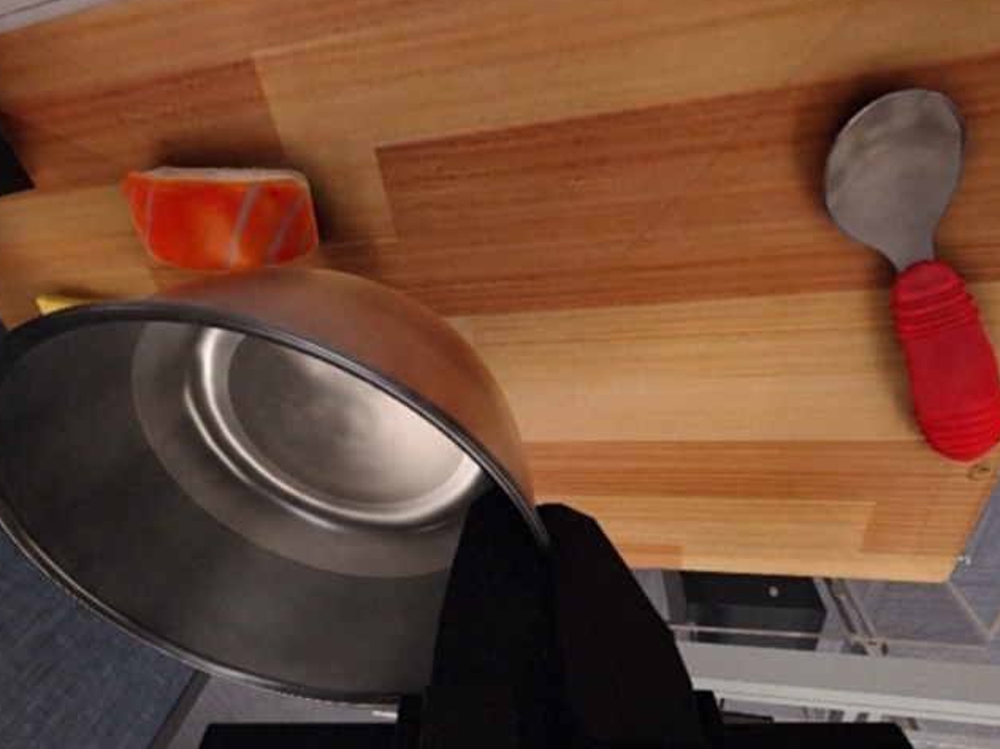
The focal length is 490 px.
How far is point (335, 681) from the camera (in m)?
0.127
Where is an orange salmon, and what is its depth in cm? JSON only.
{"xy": [281, 209], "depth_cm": 14.5}
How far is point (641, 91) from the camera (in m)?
0.130
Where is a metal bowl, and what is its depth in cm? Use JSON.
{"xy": [179, 417], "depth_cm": 13.5}
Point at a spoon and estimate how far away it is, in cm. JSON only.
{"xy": [948, 376], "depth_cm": 14.1}
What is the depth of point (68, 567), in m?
0.112
